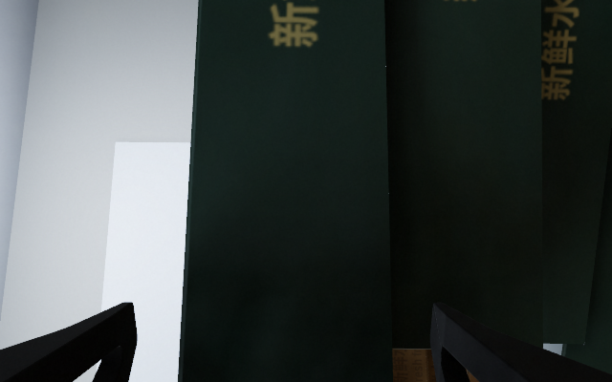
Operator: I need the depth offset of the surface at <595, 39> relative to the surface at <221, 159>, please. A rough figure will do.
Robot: approximately 4 inches
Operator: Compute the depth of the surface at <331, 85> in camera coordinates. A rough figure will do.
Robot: approximately 8 inches
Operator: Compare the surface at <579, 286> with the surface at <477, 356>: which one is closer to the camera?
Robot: the surface at <477, 356>
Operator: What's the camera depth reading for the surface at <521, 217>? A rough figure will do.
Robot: approximately 10 inches
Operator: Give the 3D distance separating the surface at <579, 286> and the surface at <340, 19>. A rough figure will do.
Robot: approximately 9 inches
